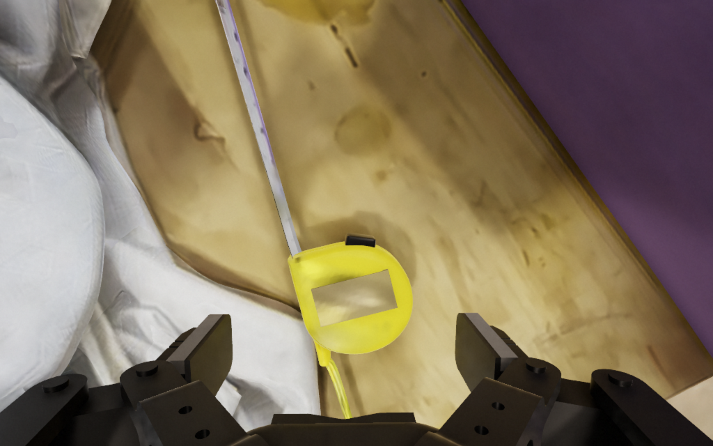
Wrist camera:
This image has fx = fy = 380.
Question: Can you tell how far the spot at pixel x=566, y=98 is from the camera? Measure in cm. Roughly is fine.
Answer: Approx. 18 centimeters

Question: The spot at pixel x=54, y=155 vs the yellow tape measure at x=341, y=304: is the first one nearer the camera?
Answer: Yep

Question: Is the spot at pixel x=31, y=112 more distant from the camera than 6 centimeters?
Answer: Yep

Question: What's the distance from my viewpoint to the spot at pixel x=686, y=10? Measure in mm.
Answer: Approx. 108 millimeters

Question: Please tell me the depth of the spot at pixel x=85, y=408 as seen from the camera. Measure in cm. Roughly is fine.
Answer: Approx. 9 centimeters

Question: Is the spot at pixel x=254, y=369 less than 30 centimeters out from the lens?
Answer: Yep

